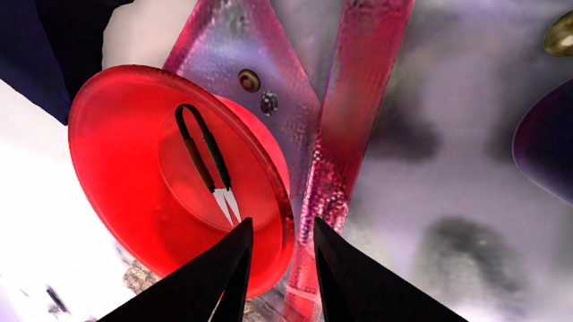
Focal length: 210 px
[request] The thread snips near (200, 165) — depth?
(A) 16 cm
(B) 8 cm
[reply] A
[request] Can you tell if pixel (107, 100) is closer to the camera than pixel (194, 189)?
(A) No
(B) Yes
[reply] B
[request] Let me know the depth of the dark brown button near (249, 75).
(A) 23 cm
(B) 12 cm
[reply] B
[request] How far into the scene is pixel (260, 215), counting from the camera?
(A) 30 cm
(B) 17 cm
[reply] B
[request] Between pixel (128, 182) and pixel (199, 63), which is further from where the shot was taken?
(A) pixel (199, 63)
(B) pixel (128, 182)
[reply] B
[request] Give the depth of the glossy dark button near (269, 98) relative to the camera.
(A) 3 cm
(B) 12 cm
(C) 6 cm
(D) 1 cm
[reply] B
